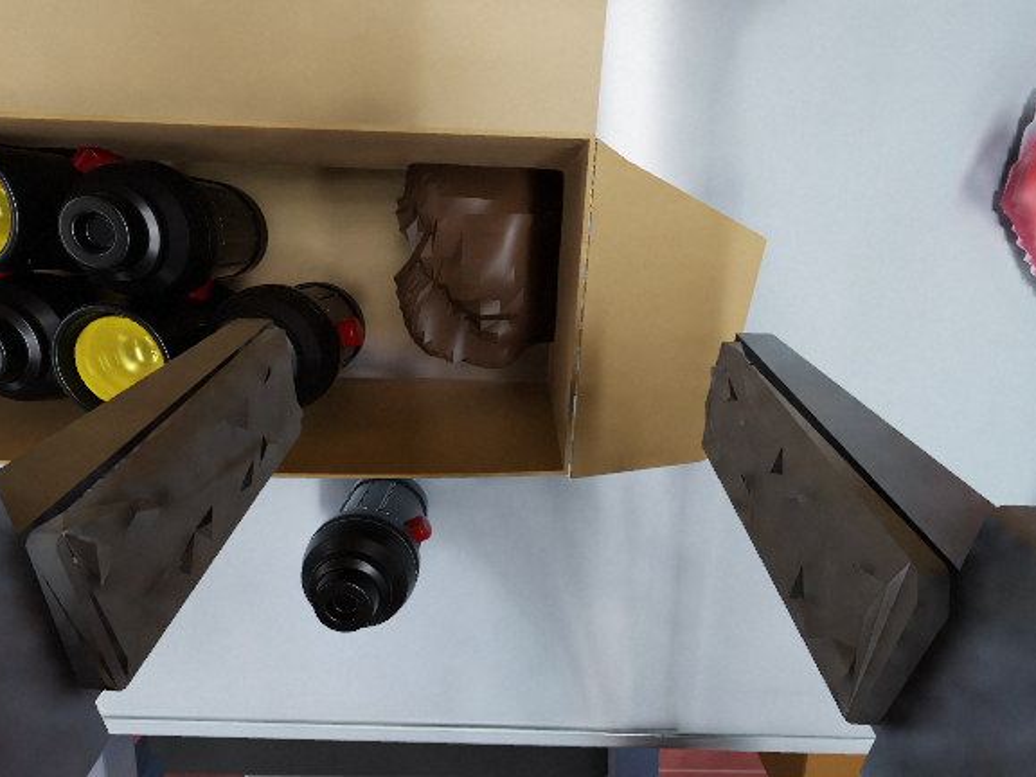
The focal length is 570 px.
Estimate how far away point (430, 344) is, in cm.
19.4
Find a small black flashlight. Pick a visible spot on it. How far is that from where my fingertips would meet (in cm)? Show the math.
Where the fingertips would meet: pixel (500, 387), depth ≈ 7.3 cm
Small black flashlight: pixel (355, 580), depth ≈ 17.6 cm
Forward = object depth − fingertip depth = 17.6 − 7.3 = 10.3 cm
Right of the fingertips ≈ -4.5 cm
Down from the fingertips ≈ 5.9 cm
Distance = √(forward² + right² + down²) = √(10.3² + (-4.5)² + 5.9²) = 12.7 cm
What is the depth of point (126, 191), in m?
0.149
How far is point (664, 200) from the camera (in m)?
0.124
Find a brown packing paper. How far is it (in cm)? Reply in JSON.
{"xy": [493, 265], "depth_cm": 17.9}
